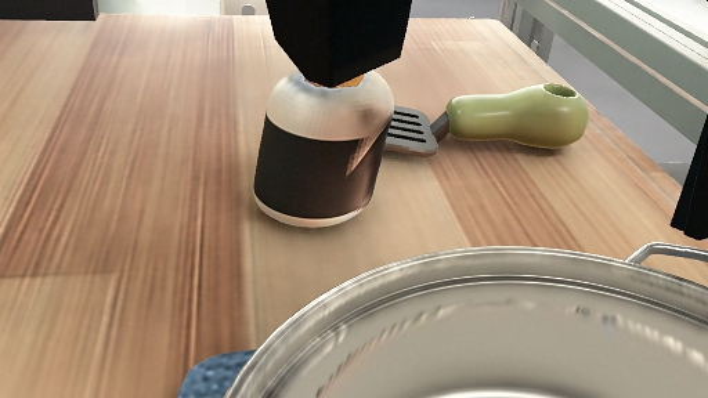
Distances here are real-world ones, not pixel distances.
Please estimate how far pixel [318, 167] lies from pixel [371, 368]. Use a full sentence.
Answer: The Euclidean distance from pixel [318, 167] to pixel [371, 368] measures 6.6 centimetres.
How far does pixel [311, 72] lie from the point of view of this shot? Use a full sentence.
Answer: The range from the camera to pixel [311, 72] is 10.3 centimetres.
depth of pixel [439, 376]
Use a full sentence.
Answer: Seen from the camera, pixel [439, 376] lies at a depth of 12.1 centimetres.
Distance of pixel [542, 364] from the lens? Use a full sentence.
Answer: From the lens, pixel [542, 364] is about 12.2 centimetres away.
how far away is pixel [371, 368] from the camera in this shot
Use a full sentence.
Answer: Measured from the camera, pixel [371, 368] is 11.1 centimetres away.
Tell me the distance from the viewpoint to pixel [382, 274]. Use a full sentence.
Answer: From the lens, pixel [382, 274] is about 10.5 centimetres away.
